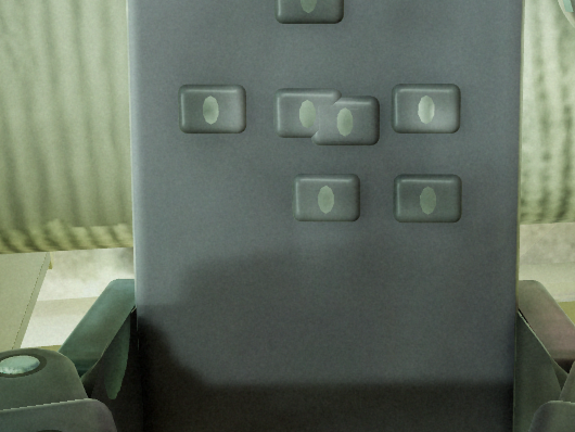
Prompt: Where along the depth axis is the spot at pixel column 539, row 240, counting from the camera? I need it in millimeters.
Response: About 1011 millimeters

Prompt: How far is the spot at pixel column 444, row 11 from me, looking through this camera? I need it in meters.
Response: About 0.126 meters

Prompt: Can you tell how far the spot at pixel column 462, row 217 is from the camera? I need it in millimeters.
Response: About 131 millimeters

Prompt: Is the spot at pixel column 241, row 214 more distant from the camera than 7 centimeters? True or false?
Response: True

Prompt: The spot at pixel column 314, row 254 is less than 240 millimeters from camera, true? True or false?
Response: True

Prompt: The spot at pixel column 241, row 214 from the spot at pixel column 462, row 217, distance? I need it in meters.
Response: About 0.028 meters

